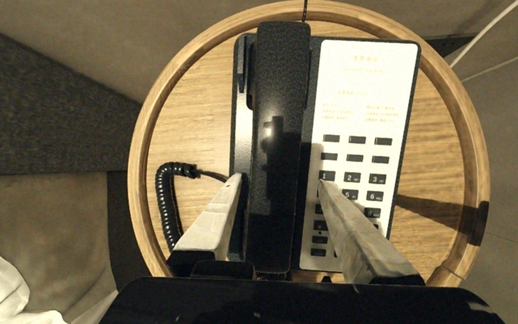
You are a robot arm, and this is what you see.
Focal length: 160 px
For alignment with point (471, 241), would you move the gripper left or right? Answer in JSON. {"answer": "right"}
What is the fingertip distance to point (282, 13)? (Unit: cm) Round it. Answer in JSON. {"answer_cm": 19}
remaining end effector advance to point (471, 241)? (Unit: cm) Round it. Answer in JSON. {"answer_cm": 2}
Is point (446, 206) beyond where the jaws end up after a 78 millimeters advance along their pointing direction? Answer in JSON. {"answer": false}
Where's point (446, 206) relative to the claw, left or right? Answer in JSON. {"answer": "right"}
